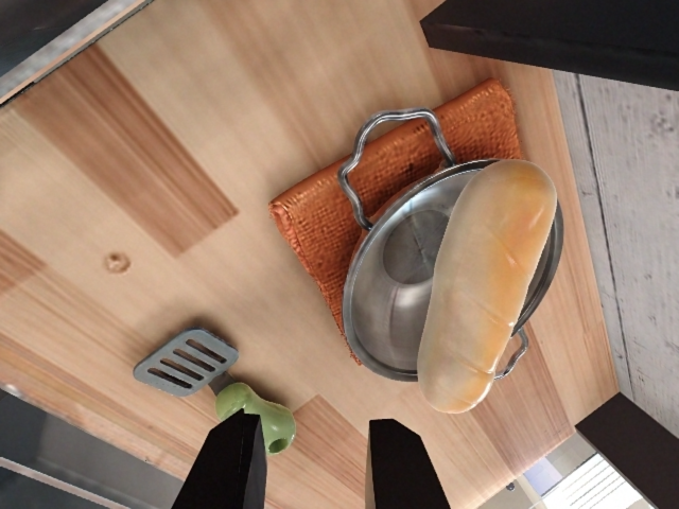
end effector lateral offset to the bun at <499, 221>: Right 5.2 centimetres.
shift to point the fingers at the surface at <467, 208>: Right 4.5 centimetres / up 3.6 centimetres.
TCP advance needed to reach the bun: 5.4 centimetres.
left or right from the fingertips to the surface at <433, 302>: Right.
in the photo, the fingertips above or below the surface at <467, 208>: Below.
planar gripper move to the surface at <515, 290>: Right 6.1 centimetres / up 1.3 centimetres.
